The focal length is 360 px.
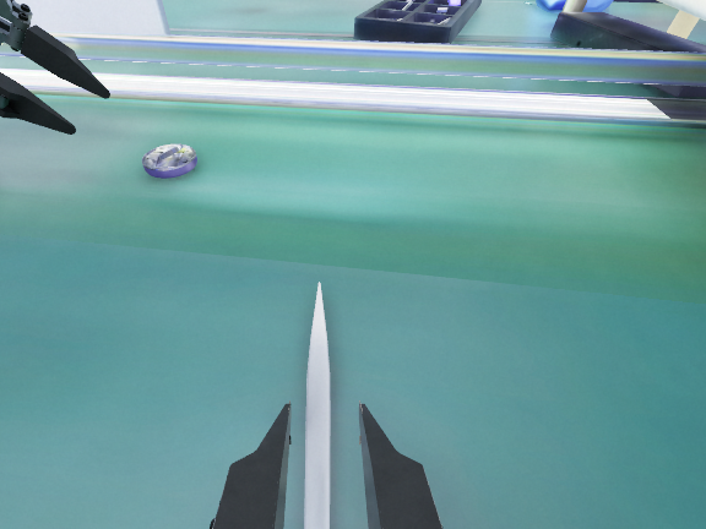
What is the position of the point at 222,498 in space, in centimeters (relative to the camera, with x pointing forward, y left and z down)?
(7.6, 2.9, 5.2)

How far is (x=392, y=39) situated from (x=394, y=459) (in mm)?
592

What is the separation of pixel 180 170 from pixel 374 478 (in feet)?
0.87

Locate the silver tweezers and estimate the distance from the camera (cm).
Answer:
[321, 403], 15.2 cm

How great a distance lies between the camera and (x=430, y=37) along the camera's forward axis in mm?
526

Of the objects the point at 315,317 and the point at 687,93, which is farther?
the point at 687,93

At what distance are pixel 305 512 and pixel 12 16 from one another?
354mm

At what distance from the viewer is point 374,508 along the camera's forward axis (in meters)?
0.08

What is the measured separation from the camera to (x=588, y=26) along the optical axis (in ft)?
1.71

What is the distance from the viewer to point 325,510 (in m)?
0.13

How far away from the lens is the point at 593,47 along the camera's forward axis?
513 millimetres

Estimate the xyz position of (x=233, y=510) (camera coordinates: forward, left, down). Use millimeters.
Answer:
(74, 26, 52)

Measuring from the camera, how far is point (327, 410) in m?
0.15

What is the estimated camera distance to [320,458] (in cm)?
13.8

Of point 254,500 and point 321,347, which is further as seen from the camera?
point 321,347

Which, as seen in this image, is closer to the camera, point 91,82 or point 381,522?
point 381,522

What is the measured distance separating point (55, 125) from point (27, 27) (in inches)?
3.41

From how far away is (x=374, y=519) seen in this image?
0.08 meters
